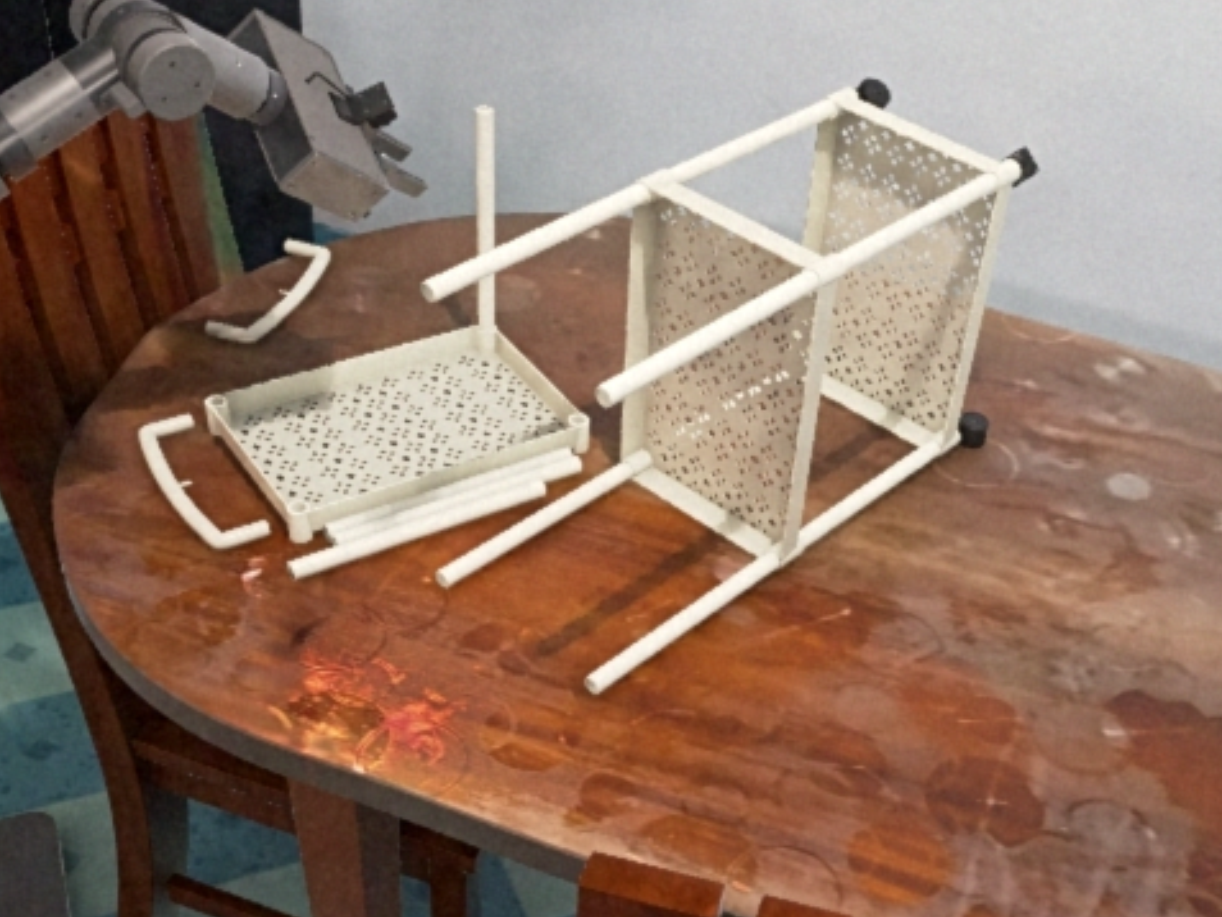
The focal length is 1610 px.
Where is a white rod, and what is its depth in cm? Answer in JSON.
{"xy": [444, 518], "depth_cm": 142.2}
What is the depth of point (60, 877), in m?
2.08
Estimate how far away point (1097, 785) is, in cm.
128.0
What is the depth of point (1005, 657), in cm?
138.0
